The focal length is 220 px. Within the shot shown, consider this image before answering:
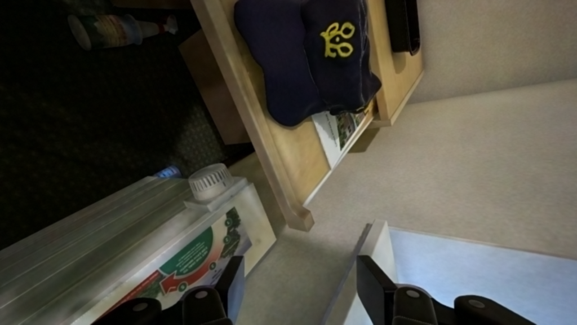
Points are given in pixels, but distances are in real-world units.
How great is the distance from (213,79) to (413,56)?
0.683 meters

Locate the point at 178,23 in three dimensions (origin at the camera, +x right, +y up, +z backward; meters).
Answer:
(-0.429, 0.538, -0.874)

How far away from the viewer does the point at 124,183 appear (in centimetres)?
73.9

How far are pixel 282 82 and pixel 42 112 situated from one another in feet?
2.447

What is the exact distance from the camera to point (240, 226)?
34.5 cm

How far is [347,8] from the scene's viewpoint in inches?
9.53

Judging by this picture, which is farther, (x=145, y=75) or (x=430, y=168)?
(x=145, y=75)

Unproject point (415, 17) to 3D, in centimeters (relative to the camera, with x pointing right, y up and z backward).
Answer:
(33.2, 37.8, -58.7)

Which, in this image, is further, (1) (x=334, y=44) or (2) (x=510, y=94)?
(2) (x=510, y=94)

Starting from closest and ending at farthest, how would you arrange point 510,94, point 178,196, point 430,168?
point 178,196 → point 430,168 → point 510,94

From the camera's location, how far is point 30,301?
0.251 meters

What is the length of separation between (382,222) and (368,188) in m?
0.138

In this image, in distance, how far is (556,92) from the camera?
62.7cm

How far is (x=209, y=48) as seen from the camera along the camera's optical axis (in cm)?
70.8

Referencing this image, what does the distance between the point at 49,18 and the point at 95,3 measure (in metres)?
0.133

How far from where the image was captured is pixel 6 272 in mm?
341

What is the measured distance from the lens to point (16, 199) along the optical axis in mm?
566
